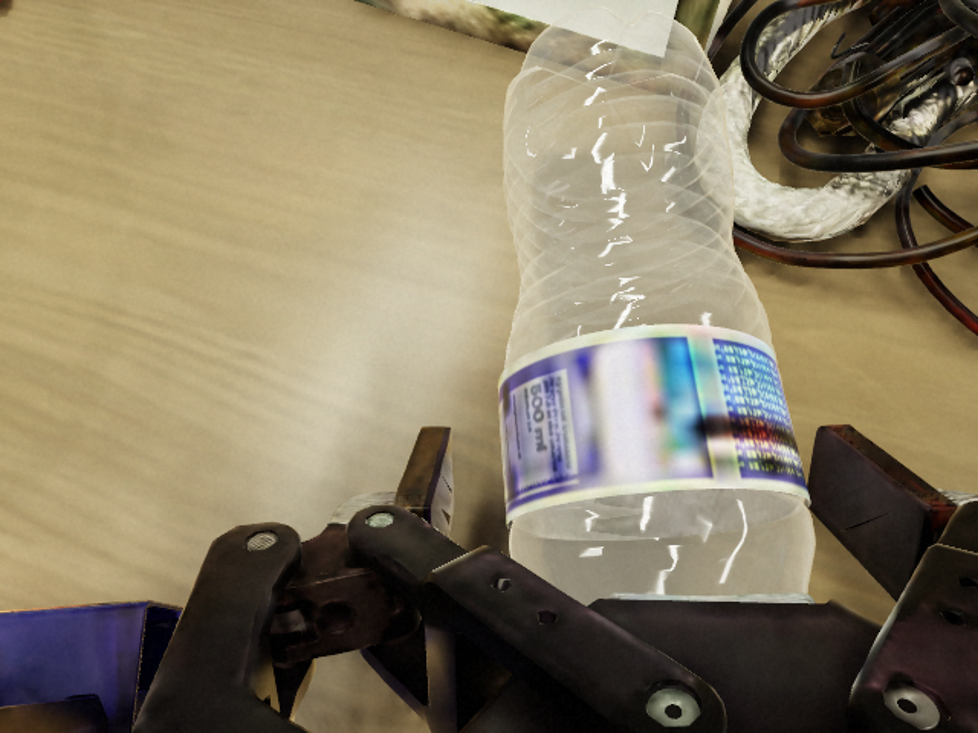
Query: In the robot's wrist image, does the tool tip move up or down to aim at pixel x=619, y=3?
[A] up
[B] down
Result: [A]
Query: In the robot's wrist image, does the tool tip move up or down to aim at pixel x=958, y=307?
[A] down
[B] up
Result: [B]
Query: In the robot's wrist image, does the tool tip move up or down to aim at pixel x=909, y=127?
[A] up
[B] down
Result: [A]
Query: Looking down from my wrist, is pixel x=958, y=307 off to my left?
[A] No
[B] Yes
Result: [A]
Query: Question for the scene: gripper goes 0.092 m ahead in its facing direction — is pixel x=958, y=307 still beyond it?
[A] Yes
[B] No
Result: [B]
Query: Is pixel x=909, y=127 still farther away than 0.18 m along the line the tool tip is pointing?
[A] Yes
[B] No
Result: [B]
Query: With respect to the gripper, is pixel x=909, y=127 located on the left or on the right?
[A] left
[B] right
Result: [B]
